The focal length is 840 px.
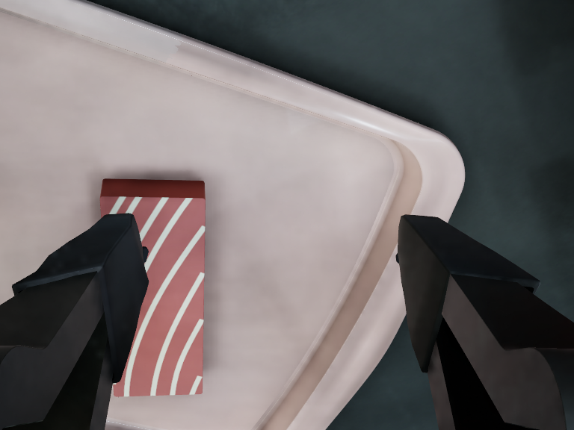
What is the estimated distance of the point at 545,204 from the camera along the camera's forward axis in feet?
0.812

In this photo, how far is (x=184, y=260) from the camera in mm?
231

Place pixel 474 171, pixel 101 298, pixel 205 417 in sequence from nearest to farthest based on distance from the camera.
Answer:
pixel 101 298, pixel 474 171, pixel 205 417

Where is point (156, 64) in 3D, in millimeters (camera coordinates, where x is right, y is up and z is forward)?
(-32, 37, 208)

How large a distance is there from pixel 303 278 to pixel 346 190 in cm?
3.2

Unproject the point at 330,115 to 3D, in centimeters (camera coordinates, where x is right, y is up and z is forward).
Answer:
(1.1, 2.5, 21.0)

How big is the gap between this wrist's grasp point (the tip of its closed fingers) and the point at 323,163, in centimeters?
6.0

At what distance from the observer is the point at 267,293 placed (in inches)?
9.93

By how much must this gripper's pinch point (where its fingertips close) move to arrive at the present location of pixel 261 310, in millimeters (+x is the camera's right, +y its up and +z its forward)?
(-5, -23, 82)

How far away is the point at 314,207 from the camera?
237 millimetres

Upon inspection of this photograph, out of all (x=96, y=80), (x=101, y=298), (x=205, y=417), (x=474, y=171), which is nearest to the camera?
(x=101, y=298)

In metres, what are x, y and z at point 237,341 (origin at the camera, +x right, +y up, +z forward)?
(-0.015, -0.039, 0.262)

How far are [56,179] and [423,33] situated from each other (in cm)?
10.3

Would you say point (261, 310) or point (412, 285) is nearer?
point (412, 285)

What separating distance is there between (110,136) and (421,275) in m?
0.100

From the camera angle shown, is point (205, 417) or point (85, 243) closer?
point (85, 243)

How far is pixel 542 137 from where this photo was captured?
23.5 centimetres

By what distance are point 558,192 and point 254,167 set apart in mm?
89

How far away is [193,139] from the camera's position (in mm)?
221

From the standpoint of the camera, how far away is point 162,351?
0.815 feet

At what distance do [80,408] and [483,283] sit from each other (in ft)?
0.230

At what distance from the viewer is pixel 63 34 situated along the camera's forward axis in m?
0.201

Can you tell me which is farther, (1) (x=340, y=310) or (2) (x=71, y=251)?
(1) (x=340, y=310)

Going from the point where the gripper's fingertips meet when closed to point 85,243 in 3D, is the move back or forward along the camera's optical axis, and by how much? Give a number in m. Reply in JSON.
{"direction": "back", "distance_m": 0.021}

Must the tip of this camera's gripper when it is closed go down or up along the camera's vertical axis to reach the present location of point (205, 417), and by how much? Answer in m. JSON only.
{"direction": "down", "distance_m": 0.062}

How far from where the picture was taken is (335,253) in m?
0.247

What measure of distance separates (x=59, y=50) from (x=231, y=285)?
8.5cm
